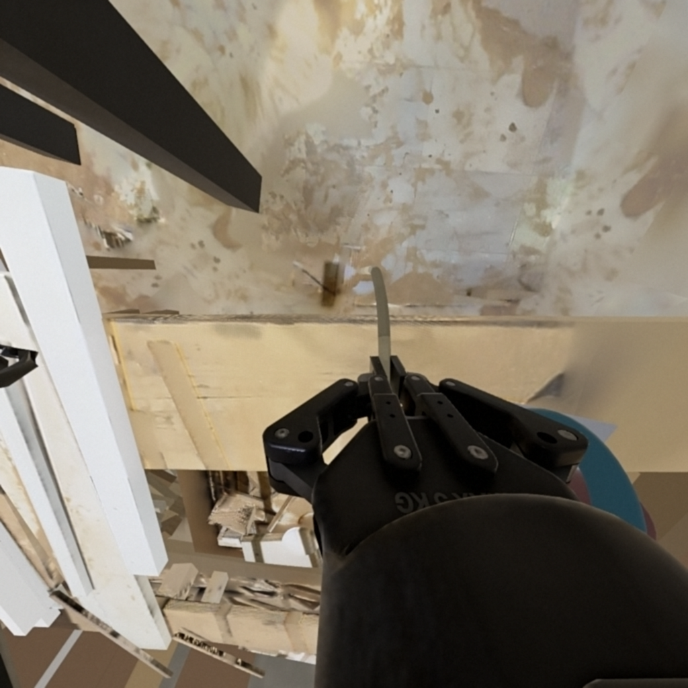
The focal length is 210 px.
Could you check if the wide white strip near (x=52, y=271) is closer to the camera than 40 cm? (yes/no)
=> Yes
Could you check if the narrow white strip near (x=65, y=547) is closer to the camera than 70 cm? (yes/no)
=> Yes
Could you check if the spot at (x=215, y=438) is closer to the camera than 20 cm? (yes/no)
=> No
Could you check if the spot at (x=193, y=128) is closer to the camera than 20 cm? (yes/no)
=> No
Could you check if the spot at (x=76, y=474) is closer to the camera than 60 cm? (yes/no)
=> Yes
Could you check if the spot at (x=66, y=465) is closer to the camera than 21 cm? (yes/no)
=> No
